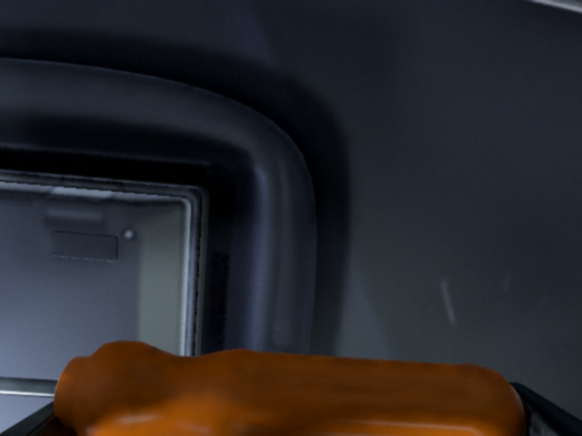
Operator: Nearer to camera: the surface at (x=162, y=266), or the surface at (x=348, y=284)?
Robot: Pretty sure it's the surface at (x=162, y=266).
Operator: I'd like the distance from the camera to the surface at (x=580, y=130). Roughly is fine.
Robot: The camera is 7 in from the surface at (x=580, y=130).
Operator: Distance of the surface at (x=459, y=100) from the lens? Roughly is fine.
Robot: I'd estimate 7 in.
